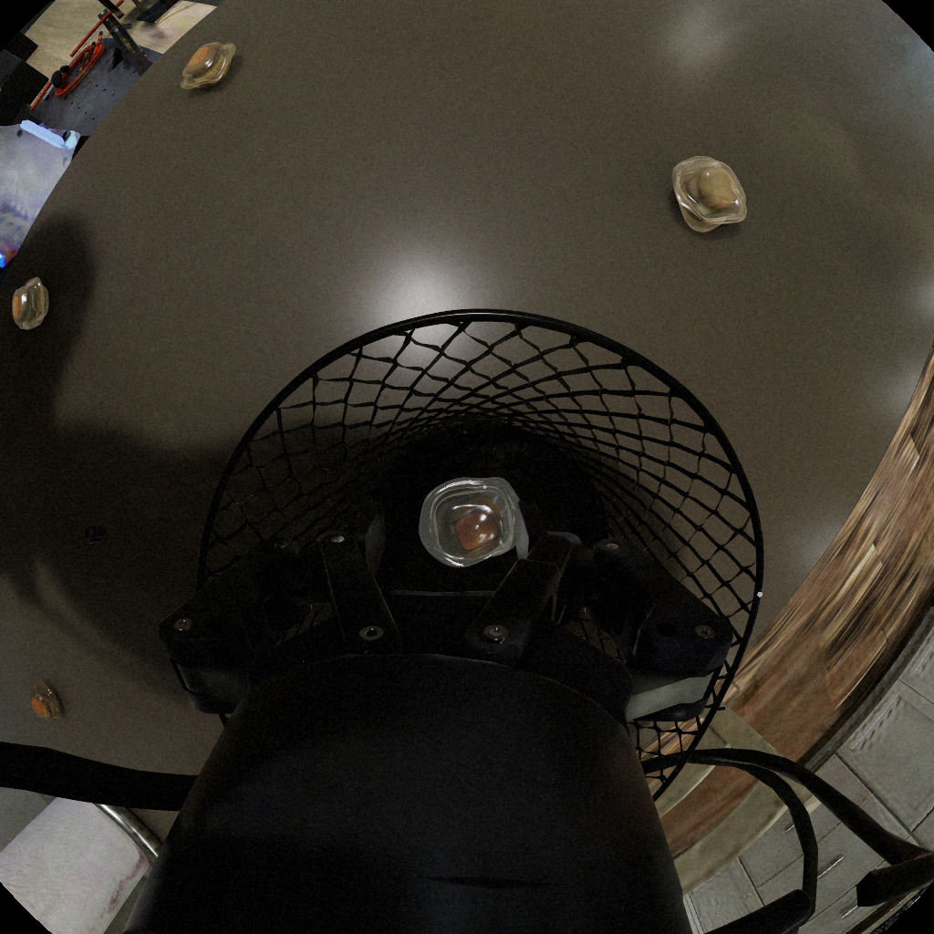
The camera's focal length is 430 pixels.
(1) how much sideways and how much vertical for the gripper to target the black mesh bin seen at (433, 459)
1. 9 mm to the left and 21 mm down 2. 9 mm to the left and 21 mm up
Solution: 2. 9 mm to the left and 21 mm up
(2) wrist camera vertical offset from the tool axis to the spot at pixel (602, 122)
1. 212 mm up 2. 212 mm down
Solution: 1. 212 mm up
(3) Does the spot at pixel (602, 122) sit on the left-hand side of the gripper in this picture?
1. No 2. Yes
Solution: 1. No
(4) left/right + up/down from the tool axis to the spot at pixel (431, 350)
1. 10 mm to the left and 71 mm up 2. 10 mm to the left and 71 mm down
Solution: 1. 10 mm to the left and 71 mm up
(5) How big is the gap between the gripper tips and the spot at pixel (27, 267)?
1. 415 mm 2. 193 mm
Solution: 1. 415 mm
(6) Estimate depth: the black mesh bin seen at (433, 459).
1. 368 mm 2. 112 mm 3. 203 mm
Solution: 3. 203 mm
